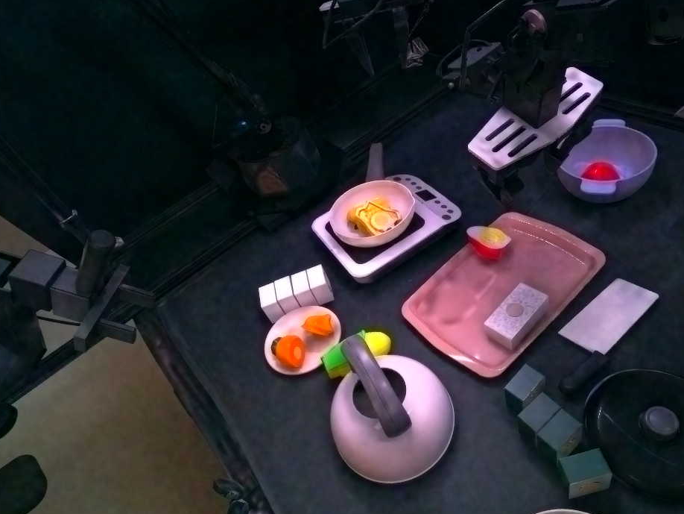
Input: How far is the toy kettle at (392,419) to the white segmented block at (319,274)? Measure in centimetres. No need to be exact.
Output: 27 cm
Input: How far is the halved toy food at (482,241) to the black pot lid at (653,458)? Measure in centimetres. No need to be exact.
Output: 28 cm
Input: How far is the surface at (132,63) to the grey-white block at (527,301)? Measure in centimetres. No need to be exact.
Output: 70 cm
